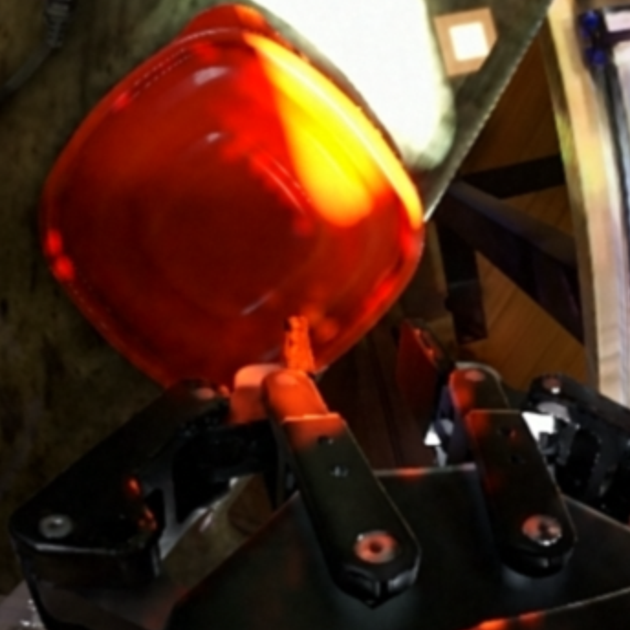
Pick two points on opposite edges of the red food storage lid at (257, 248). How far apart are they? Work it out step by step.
Real span ≈ 15.7 cm
Edge pixels: (106, 97), (353, 344)
Apparent span = √((353 − 106)² + (344 − 97)²) = 349 px
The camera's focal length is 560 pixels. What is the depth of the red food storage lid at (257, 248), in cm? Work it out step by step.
Distance from the camera = focal length × real span ÷ apparent span = 560 × 15.7 ÷ 349 = 25.2 cm
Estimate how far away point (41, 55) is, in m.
0.226
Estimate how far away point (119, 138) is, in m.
0.241
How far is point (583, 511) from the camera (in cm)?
8.0
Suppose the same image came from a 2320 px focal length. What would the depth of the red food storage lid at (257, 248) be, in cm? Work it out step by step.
Distance from the camera = focal length × real span ÷ apparent span = 2320 × 15.7 ÷ 349 = 104.4 cm
